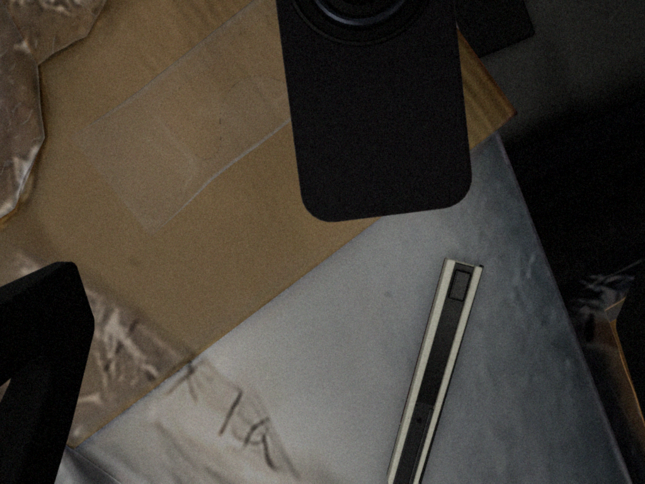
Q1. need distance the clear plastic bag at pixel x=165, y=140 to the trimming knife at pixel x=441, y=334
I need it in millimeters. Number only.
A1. 171

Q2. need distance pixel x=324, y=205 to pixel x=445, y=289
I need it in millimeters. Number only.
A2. 162

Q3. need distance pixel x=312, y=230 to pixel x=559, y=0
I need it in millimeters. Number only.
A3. 667

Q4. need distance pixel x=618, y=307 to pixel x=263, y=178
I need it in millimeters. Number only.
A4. 300

